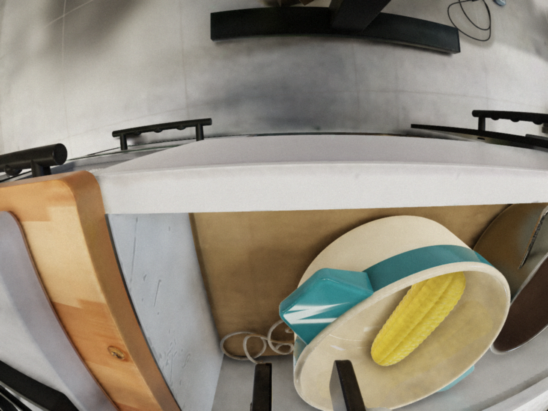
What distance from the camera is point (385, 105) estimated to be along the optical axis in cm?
57.0

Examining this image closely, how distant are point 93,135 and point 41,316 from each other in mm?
726

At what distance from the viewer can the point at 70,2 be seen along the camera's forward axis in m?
0.480

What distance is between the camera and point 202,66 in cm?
55.7

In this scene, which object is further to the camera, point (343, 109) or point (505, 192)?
point (343, 109)

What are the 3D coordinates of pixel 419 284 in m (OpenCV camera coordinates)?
(0.090, 0.049, 0.145)

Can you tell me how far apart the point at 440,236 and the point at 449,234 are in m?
0.013

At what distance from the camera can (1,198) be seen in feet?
0.189

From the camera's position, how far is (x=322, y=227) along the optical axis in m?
0.150

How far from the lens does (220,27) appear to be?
0.495m

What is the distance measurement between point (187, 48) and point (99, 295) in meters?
0.642

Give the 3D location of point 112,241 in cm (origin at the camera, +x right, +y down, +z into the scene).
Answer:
(-5.0, 1.1, 7.2)

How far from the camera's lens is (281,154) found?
8.4cm

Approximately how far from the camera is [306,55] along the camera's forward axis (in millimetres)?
544

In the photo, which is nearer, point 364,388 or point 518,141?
point 364,388

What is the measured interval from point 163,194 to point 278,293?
12.0cm

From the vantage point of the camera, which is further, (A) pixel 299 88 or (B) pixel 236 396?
(A) pixel 299 88
